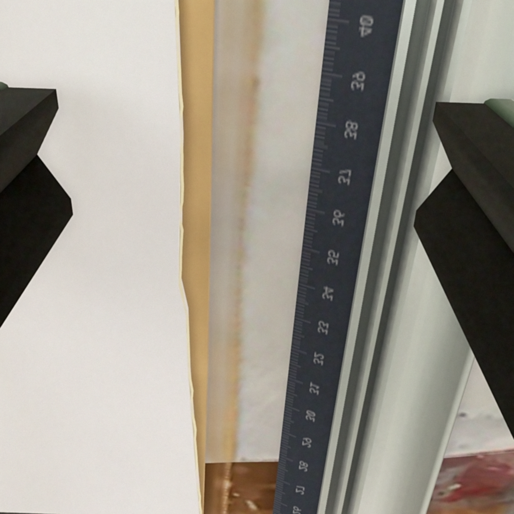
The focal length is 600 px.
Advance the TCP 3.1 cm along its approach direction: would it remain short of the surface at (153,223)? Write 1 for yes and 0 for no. 0
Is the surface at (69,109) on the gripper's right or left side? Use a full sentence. The lateral correction needed for the surface at (69,109) is to the left.
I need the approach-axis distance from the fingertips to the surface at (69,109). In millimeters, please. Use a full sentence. In the gripper's forward direction, the gap from the tips to the surface at (69,109) measures 16 mm.
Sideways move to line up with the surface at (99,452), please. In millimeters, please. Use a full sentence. The lateral move that lines the hand up with the surface at (99,452) is 41 mm to the left.
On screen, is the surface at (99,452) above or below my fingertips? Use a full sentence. The surface at (99,452) appears below the fingertips in the photo.
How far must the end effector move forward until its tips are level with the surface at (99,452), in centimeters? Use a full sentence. For the fingertips to be even with the surface at (99,452), the arm must advance 1.7 cm.
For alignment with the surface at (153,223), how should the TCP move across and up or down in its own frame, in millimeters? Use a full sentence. The sideways and vertical offset from the gripper's axis to the surface at (153,223) is 20 mm to the left and 22 mm down.
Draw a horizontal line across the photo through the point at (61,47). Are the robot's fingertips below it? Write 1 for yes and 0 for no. 1.
